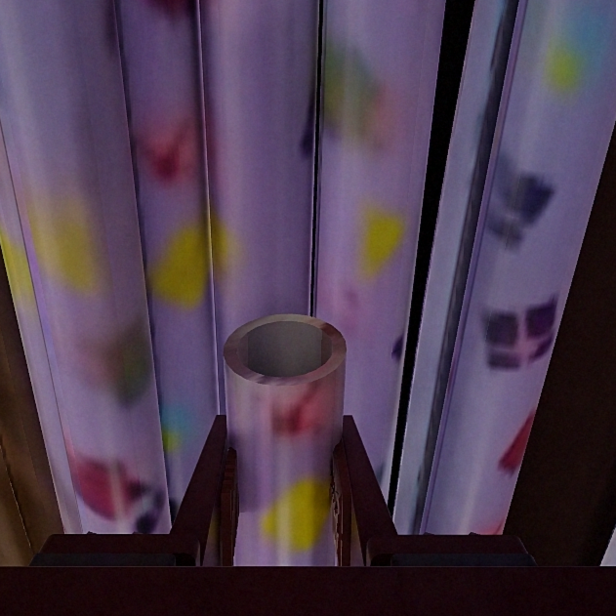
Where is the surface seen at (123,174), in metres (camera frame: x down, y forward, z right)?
(-0.031, 0.177, -0.043)

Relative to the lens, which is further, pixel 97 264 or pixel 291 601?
pixel 97 264

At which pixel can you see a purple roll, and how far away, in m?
(102, 382), 0.200 m

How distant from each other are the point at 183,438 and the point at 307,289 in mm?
64

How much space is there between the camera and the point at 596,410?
279mm

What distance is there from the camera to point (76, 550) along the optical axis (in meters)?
0.128

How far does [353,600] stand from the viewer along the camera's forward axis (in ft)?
0.365

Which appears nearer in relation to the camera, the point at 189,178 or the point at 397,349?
the point at 189,178

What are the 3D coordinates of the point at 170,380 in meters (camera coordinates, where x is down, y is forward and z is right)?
(0.021, 0.230, -0.041)

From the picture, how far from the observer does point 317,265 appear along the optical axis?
0.219 metres

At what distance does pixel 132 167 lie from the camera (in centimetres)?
18.3

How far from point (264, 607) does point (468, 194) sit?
0.142 m

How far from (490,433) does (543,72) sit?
112 millimetres

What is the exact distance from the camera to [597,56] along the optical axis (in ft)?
0.581

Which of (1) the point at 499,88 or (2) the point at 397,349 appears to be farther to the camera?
(2) the point at 397,349

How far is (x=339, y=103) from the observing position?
0.187m

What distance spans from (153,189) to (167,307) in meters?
0.036

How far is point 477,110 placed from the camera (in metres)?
0.204
